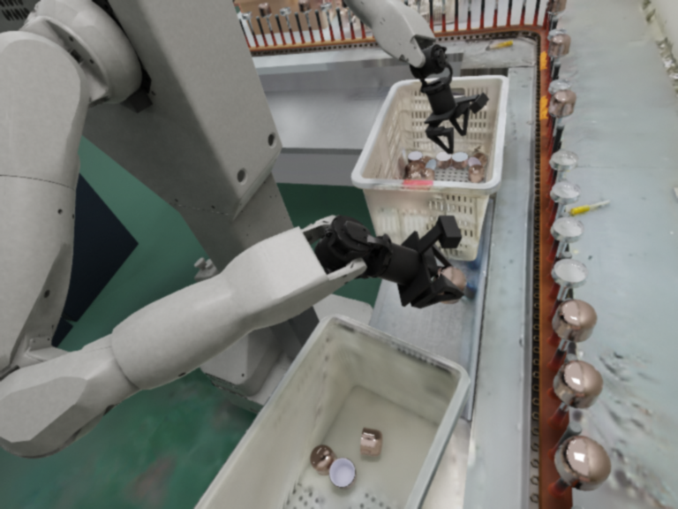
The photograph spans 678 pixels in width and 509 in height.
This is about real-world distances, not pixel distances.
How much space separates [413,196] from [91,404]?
79.4 centimetres

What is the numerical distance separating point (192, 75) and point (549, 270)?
2.556 feet

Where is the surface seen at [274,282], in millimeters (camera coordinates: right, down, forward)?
(-83, 35, 515)

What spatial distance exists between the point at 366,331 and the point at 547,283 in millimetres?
394

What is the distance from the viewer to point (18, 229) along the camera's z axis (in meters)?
0.494

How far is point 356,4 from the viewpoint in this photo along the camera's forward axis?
984 millimetres

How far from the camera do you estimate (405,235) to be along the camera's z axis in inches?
45.36

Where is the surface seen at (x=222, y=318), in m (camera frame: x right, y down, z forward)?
(-0.147, 0.080, 0.510)

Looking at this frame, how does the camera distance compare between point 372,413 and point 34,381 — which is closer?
point 34,381

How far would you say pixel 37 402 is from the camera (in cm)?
47.0

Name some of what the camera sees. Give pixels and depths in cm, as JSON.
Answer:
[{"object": "shiny copper cap", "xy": [375, 439], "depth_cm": 84.8}]

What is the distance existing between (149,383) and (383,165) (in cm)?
92.0

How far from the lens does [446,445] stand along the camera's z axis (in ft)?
2.073

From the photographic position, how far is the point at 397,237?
3.833 feet

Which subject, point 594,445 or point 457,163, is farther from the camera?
point 457,163

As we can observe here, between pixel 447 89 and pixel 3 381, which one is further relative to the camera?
pixel 447 89

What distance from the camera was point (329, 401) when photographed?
902 millimetres

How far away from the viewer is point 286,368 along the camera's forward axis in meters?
1.477
